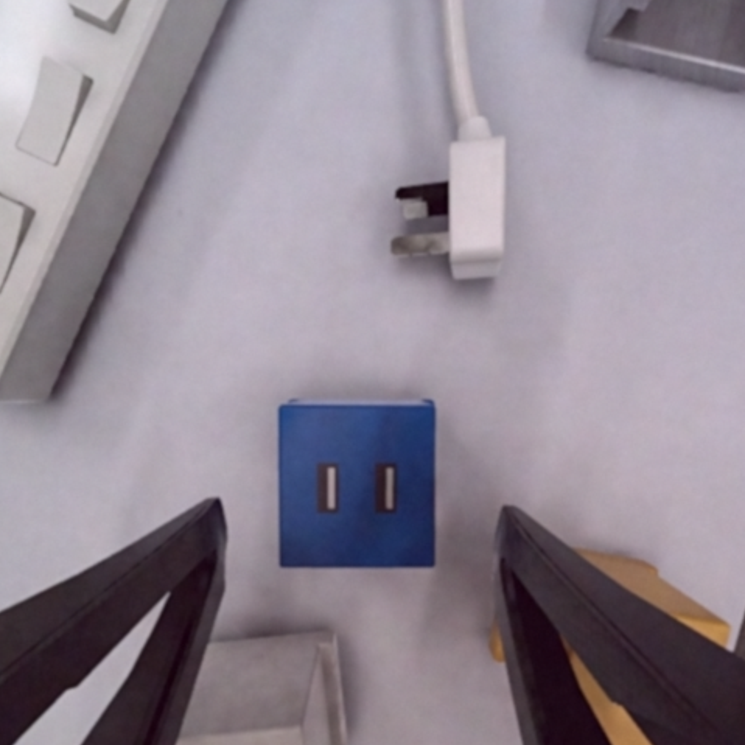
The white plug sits 0.10 m from the gripper's fingertips.
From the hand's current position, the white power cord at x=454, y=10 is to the right.
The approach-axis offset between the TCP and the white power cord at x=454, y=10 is 0.09 m.
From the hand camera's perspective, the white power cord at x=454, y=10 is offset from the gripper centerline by 0.12 m up.
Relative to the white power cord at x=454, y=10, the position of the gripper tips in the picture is lower.
